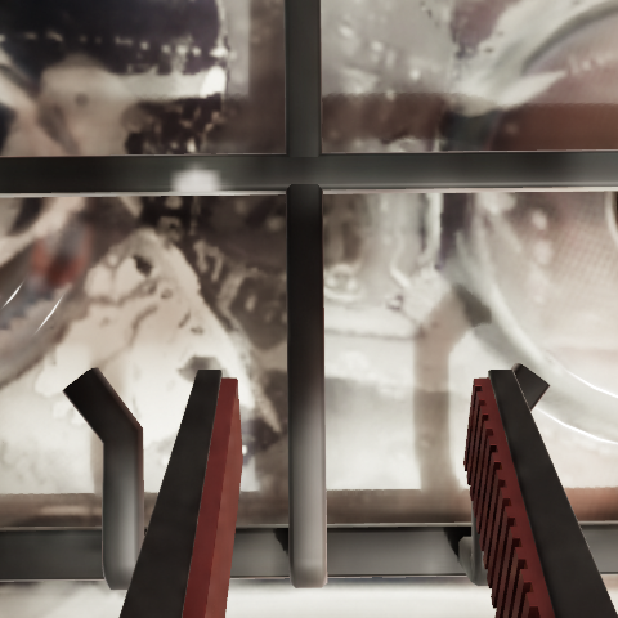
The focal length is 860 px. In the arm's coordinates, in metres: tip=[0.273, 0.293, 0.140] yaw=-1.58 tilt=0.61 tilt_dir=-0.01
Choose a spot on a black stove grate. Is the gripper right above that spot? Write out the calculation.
Black stove grate: pixel (332, 547)
Going straight down, the gripper lands at: (340, 389)
Error right in the picture ≈ -0.003 m
Error up in the picture ≈ -0.047 m
Picture right, in the arm's axes = (cos(yaw), sin(yaw)) = (cos(-1.58), sin(-1.58)) = (-0.009, -1.000)
Picture up, in the arm's axes = (-sin(yaw), cos(yaw)) = (1.000, -0.009)
Move = error right * picture right + error up * picture up = -0.003 * (-0.009, -1.000) + (-0.047) * (1.000, -0.009) = (-0.047, 0.003) m
New position = tip + move = (0.273, 0.293) + (-0.047, 0.003) = (0.226, 0.296) m
Length of the move = sqrt((-0.047)^2 + 0.003^2) = 0.047 m
Lined up (within 0.02 m)? 0.047 >= 0.02, so no
